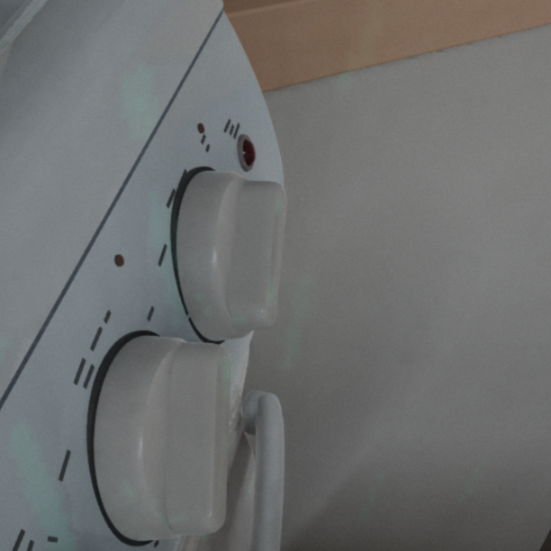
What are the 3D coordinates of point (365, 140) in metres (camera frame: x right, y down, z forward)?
(0.046, -0.068, 0.452)

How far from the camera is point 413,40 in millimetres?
407

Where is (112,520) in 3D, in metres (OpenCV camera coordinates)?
(-0.040, 0.060, 0.219)

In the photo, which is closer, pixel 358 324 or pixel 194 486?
pixel 194 486

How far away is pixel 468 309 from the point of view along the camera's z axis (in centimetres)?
61.2

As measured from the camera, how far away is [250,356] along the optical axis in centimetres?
51.3

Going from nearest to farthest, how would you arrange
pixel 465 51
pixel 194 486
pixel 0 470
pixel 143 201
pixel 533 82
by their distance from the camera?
1. pixel 0 470
2. pixel 194 486
3. pixel 143 201
4. pixel 465 51
5. pixel 533 82

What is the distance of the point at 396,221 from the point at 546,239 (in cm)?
15.5

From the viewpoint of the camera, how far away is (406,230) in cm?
51.7

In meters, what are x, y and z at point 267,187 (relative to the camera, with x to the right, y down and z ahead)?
(-0.002, -0.028, 0.285)

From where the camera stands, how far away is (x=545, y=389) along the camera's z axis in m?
0.77

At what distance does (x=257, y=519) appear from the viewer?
406 mm

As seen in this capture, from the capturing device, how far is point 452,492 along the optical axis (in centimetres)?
80.4

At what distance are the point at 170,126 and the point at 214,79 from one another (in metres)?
0.04

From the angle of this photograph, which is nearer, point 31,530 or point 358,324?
point 31,530

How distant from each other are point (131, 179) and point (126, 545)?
3.82 inches

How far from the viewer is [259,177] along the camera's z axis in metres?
0.34

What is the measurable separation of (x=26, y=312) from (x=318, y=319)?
0.34 metres

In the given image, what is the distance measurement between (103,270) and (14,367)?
44 mm

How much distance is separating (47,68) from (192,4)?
7.8 cm

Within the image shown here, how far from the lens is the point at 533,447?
842 mm

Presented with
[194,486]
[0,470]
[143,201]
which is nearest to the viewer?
[0,470]

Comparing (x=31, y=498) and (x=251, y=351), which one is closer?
(x=31, y=498)
